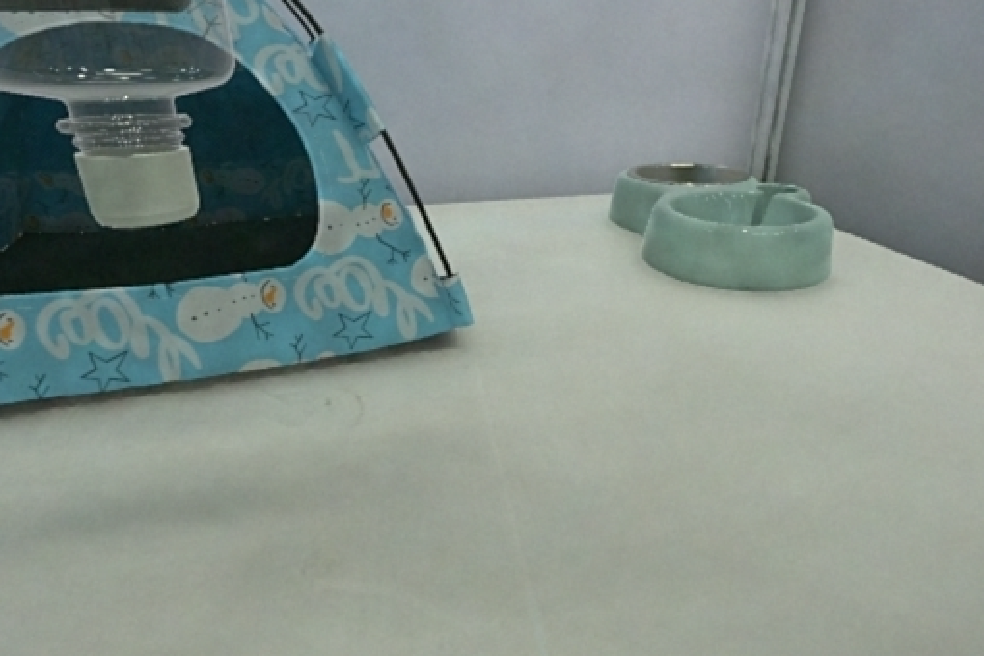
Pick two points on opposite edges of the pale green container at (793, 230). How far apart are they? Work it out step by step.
Actual size: about 21.0 cm
Edge pixels: (623, 227), (833, 237)
Apparent size = sqrt((833 - 623)^2 + (237 - 227)^2) = 210 px
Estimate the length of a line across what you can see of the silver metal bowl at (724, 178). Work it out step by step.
Actual size: about 13.1 cm
Edge pixels: (627, 170), (750, 178)
Apparent size = sqrt((750 - 627)^2 + (178 - 170)^2) = 123 px
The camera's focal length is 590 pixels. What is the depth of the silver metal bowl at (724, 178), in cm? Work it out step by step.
Distance from the camera = focal length * actual size / apparent size = 590 * 13.1 / 123 = 62.8 cm
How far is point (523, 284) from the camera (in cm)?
49.8
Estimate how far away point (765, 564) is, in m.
0.224
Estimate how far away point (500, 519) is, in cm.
24.8
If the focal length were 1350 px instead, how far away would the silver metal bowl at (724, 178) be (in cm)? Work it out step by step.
Distance from the camera = focal length * actual size / apparent size = 1350 * 13.1 / 123 = 143.8 cm
